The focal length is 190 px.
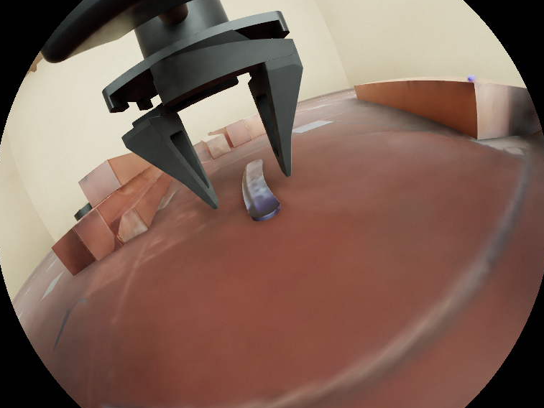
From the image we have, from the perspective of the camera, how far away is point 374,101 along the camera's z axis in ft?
1.32

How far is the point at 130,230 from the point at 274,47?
216mm

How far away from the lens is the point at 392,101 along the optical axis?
28.5 centimetres

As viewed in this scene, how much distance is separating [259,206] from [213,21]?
11.6 cm

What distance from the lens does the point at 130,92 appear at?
0.07m

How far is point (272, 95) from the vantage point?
3.37 inches

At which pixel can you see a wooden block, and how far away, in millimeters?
[210, 142], 382 millimeters

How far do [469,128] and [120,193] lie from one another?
1.372 feet

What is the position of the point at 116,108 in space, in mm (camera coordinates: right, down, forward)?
(-79, -49, 67)

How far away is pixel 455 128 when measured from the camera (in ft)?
0.41

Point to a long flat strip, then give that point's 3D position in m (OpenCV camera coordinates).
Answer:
(258,194), at (-0.010, -0.007, 0.144)

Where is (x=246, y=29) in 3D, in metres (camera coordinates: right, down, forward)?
(-0.012, -0.085, 0.066)

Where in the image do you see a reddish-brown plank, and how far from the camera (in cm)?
(141, 218), 17.5 cm

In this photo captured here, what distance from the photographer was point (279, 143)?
0.11 metres

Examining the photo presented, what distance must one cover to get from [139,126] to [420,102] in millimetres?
306

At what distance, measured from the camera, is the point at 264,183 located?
0.16m

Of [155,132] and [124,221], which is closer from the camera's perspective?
[155,132]

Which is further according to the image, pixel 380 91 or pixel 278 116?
pixel 380 91

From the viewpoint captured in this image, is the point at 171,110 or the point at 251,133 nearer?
the point at 171,110

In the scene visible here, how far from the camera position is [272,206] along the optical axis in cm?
12.0

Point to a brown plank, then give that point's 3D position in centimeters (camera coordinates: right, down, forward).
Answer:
(434, 93), at (18.8, -12.9, 14.0)
